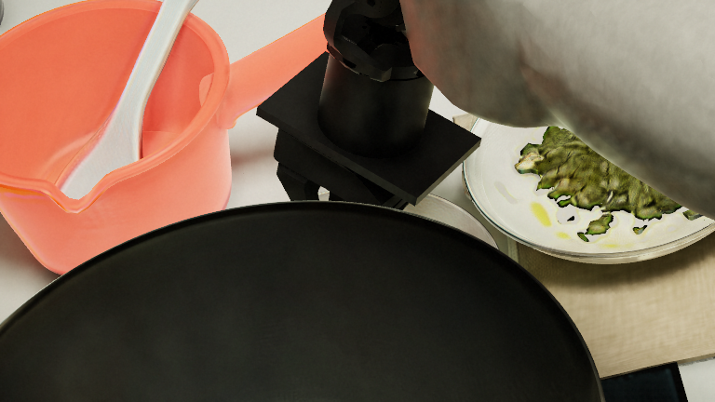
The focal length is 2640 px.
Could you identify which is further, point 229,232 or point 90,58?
point 90,58

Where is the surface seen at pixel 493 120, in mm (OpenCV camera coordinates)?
(63, -37, 1217)

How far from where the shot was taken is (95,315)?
4.431 feet

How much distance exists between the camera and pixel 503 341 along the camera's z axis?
51.22 inches

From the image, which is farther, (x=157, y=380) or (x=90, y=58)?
(x=90, y=58)

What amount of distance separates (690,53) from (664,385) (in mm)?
407

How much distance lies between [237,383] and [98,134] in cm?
29.3

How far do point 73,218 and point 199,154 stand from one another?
0.082 metres

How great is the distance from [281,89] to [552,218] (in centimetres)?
21.2

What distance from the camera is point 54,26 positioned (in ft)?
5.304

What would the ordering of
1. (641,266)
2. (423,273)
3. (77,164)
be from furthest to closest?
(77,164) → (641,266) → (423,273)

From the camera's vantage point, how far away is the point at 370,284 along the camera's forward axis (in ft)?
4.417

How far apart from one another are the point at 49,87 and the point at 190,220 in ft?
1.031

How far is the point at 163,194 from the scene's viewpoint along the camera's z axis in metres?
1.532

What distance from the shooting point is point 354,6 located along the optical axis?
4.291 feet

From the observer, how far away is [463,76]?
48.07 inches

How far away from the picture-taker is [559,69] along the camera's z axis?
1.129 metres

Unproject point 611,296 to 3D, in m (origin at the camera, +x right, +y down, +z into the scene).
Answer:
(0.143, 0.054, 1.486)

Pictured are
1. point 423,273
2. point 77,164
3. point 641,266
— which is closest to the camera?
point 423,273

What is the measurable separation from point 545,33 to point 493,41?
4.4 cm

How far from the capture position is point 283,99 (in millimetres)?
1401

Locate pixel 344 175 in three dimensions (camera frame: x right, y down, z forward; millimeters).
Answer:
(-7, -13, 1388)

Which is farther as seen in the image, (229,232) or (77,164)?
(77,164)
